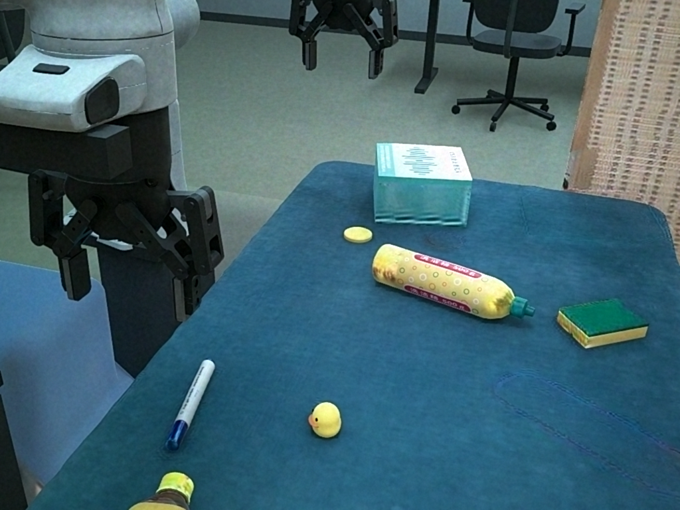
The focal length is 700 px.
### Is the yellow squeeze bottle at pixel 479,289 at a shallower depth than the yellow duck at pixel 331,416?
No

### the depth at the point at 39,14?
425 millimetres

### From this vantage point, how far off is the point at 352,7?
895 millimetres

